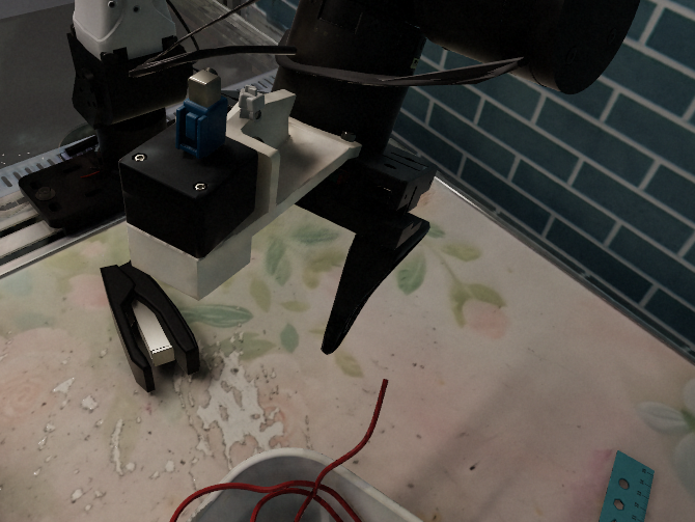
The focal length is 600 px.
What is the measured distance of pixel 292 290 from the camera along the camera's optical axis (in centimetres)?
54.0

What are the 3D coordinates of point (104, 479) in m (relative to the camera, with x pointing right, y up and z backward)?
(-0.160, -0.143, -0.419)

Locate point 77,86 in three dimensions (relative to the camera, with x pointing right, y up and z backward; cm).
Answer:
(-22.4, 14.5, -50.1)

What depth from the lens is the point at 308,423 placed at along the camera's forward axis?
461 mm

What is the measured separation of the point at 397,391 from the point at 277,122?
0.318 meters

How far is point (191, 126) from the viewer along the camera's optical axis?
6.78 inches

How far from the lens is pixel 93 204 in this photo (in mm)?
548

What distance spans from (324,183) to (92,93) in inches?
12.74

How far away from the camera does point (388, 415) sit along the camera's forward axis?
0.474 metres

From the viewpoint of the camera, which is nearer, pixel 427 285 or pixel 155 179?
pixel 155 179

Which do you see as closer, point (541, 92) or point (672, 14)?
point (672, 14)

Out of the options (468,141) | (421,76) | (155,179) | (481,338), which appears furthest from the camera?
(468,141)

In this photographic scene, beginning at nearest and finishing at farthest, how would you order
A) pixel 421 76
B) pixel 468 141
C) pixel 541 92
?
pixel 421 76, pixel 541 92, pixel 468 141

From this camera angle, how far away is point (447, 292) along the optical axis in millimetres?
561

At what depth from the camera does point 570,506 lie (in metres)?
0.444

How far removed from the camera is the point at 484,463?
1.503 ft

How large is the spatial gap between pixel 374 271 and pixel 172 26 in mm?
328

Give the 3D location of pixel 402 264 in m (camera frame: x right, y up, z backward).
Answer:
(0.054, -0.002, -0.577)

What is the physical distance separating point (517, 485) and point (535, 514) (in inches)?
0.87

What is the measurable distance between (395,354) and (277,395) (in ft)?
0.341

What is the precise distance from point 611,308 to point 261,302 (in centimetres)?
33.0

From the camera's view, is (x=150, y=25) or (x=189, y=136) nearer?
(x=189, y=136)

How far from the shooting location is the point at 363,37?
229 millimetres
